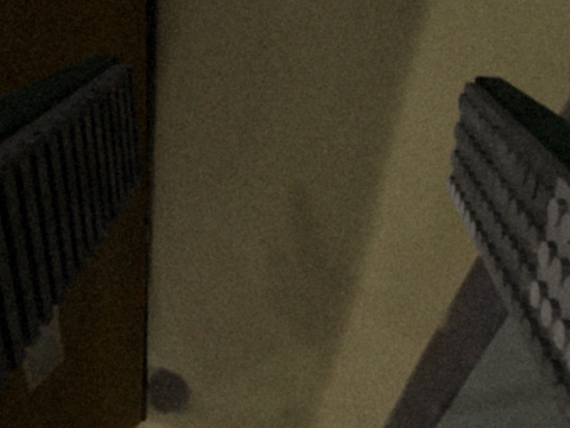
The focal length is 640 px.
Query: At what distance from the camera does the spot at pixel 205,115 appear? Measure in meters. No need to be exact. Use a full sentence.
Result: The camera sees the spot at pixel 205,115 at a depth of 0.30 meters.
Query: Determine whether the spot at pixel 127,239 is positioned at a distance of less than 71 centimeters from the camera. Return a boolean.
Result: true
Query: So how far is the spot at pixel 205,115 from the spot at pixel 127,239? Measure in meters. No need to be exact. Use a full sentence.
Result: distance from the spot at pixel 205,115 to the spot at pixel 127,239 is roughly 0.08 meters
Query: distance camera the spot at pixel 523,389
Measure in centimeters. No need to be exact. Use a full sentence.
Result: The range from the camera to the spot at pixel 523,389 is 142 centimeters.
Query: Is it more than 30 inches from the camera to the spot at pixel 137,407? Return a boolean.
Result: false
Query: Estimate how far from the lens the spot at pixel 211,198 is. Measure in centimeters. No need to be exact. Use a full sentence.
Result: In camera coordinates, the spot at pixel 211,198 has a depth of 33 centimeters.
